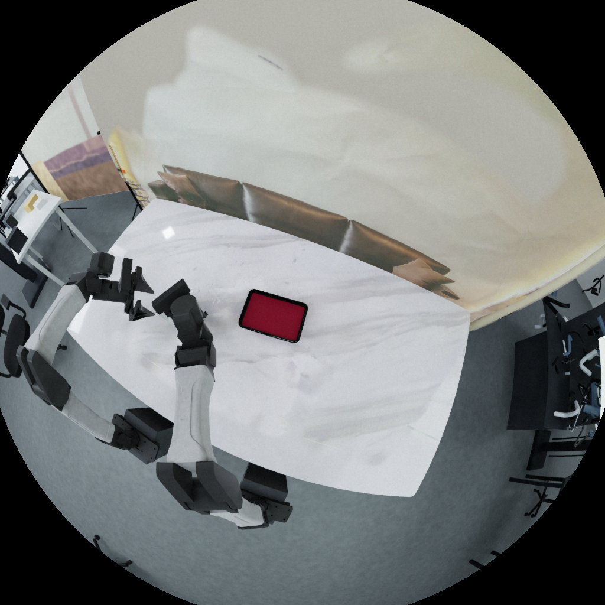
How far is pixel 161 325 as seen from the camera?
63.0 cm

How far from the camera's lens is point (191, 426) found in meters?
0.259

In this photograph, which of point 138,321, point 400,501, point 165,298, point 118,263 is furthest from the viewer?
point 400,501

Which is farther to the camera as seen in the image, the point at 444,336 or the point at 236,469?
the point at 236,469

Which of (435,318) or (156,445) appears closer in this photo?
(156,445)

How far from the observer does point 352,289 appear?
75.8 cm

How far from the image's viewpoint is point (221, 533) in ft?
2.702

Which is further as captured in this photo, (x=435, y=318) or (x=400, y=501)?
(x=400, y=501)

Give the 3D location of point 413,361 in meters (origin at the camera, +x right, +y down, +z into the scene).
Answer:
(0.384, 0.204, 0.682)

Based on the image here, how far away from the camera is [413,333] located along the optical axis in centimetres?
72.1

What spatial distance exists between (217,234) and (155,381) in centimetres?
57.8

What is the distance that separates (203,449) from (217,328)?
456 millimetres

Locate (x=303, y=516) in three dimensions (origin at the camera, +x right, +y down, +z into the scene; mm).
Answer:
(6, 1389, 958)

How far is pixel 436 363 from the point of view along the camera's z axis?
2.251ft

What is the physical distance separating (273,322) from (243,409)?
0.273 meters

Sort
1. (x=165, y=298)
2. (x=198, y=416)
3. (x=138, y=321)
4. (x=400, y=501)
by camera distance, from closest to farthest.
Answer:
(x=198, y=416) < (x=165, y=298) < (x=138, y=321) < (x=400, y=501)

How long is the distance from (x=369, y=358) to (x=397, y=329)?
0.504 feet

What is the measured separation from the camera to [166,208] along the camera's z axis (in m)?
0.818

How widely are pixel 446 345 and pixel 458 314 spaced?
171 millimetres

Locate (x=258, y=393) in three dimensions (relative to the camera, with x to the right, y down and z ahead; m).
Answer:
(-0.128, 0.263, 0.596)

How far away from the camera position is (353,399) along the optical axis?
2.022 feet

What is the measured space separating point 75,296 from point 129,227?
0.659 metres

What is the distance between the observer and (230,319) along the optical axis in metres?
0.668
